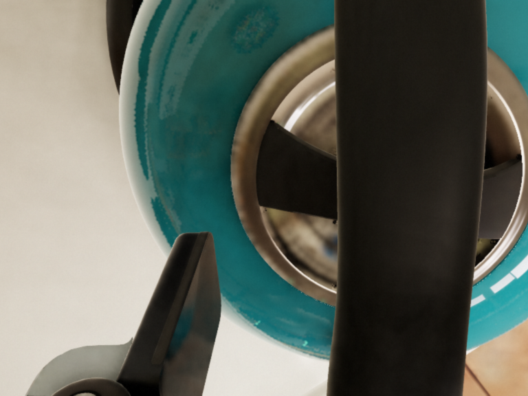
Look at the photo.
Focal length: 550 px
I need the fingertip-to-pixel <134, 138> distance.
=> about 0.111 m
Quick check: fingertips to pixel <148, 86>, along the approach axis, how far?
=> about 0.076 m
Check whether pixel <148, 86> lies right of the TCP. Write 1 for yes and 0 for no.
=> 0
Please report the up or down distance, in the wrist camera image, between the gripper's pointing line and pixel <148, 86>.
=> up 0.009 m
